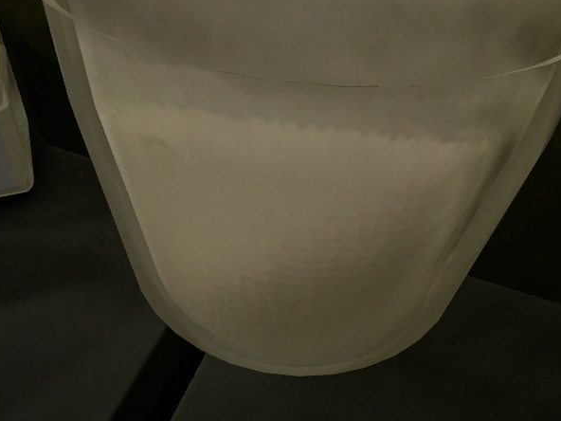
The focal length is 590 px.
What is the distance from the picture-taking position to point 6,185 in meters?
0.23

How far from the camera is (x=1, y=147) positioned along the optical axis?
0.707 feet

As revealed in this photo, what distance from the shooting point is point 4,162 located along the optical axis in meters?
0.22

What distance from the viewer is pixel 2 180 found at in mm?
225

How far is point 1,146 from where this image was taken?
0.706 feet
